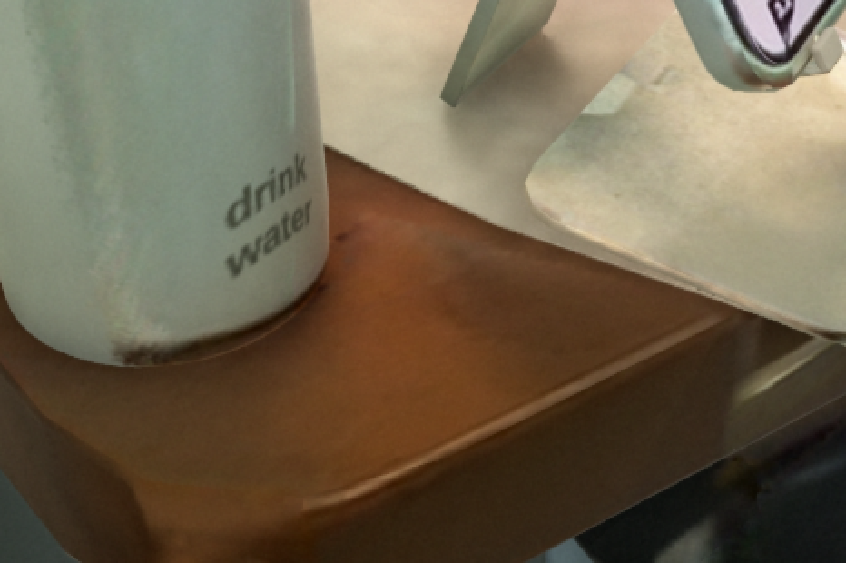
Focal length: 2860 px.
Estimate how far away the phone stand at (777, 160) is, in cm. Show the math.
Real size: about 5.4 cm
Edge pixels: (721, 297), (832, 27)
Size in the image = sqrt((832 - 721)^2 + (297 - 27)^2) = 292 px
Depth = focal length * real size / size in the image = 2860 * 5.4 / 292 = 52.9 cm
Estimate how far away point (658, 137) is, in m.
0.56
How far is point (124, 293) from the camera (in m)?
0.50
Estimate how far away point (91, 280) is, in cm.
49.9
